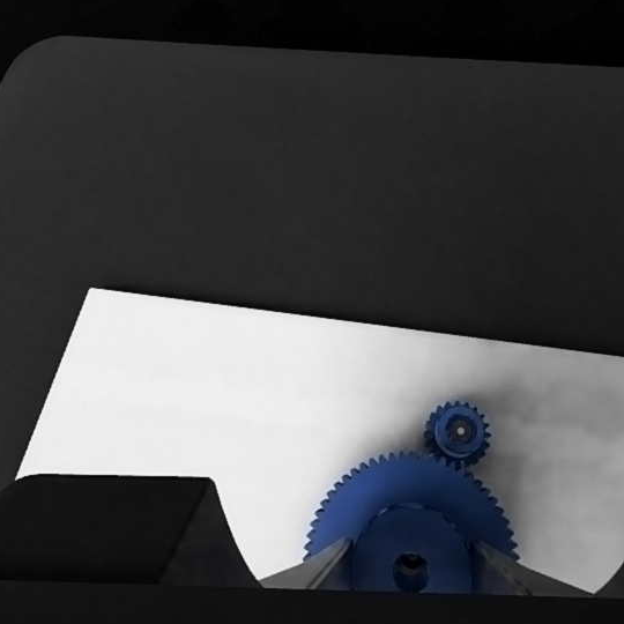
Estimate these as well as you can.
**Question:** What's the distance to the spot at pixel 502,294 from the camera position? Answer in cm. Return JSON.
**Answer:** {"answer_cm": 21}

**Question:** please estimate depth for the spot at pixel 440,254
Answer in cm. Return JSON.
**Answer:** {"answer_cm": 22}

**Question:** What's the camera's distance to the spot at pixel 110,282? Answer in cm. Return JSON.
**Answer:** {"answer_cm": 24}

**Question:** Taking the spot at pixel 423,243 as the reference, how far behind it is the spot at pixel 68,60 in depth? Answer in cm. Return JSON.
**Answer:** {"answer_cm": 7}

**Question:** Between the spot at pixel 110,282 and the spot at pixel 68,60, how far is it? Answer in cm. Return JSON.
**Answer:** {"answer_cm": 14}

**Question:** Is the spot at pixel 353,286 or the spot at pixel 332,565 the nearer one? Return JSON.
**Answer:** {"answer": "spot at pixel 332,565"}

